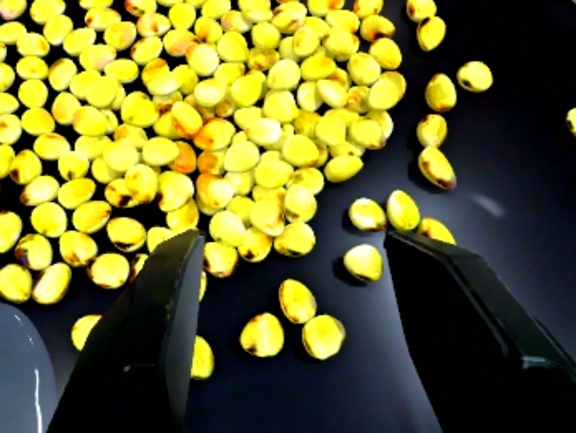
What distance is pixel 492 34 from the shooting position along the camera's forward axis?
34.8 centimetres

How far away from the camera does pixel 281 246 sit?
254mm

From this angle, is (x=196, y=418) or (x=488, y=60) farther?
(x=488, y=60)

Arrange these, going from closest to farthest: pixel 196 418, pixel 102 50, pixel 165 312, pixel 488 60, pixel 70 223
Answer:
1. pixel 165 312
2. pixel 196 418
3. pixel 70 223
4. pixel 102 50
5. pixel 488 60

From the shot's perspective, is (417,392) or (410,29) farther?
(410,29)

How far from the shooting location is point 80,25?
12.82 inches

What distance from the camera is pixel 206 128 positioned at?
26.7 cm

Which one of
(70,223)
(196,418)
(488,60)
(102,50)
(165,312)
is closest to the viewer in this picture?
(165,312)

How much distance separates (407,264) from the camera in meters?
0.10

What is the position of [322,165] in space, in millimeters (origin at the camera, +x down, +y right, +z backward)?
(-37, 24, -292)

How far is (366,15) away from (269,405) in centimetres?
30.6

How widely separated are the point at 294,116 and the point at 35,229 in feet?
0.66

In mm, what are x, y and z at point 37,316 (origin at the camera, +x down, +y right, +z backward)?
(65, -163, -236)

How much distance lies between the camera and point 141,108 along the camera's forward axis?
0.27m

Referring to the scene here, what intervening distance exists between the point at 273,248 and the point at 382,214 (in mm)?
76

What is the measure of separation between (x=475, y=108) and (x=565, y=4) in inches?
5.58

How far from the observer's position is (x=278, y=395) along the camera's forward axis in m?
0.23

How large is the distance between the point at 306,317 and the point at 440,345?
0.532ft

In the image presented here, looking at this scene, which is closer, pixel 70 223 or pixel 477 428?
pixel 477 428

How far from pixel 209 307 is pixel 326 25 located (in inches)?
9.49

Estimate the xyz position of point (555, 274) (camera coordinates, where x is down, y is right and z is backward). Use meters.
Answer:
(0.038, 0.172, -0.274)

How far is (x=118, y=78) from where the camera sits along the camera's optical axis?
11.61 inches

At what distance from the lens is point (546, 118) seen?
1.048 ft
